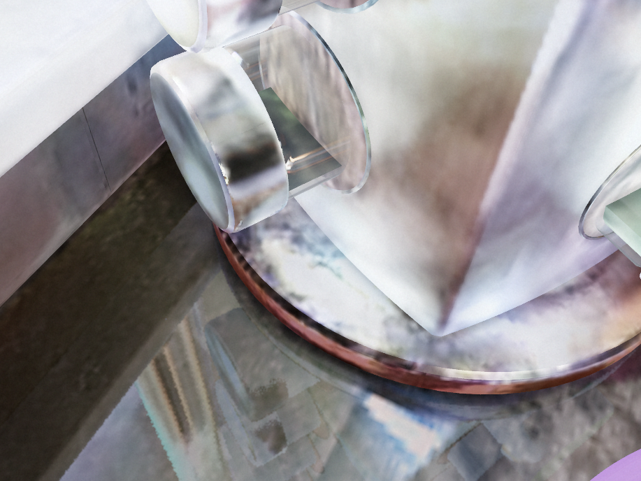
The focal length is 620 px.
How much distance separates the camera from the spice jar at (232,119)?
Approximately 138 mm
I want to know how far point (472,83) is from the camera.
Approximately 114 mm
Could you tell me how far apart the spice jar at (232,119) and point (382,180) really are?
Approximately 40 mm
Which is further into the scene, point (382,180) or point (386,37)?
Point (382,180)
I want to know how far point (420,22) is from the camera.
Approximately 116 mm
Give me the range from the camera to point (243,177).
Approximately 142 mm
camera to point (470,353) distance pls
Approximately 178 mm
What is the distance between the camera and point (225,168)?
Approximately 139 mm
